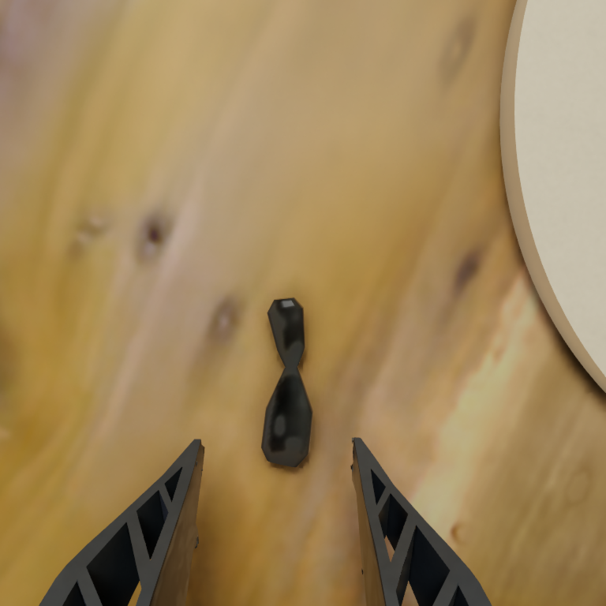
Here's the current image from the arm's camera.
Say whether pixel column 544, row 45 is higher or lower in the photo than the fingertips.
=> Higher.
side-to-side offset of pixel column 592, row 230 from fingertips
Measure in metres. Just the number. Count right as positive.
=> 0.074
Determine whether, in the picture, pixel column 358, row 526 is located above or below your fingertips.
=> Below.
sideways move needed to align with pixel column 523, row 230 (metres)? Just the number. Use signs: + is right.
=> 0.059
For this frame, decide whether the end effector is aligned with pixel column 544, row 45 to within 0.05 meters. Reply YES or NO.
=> NO.
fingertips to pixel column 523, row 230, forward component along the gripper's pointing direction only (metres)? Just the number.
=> 0.043
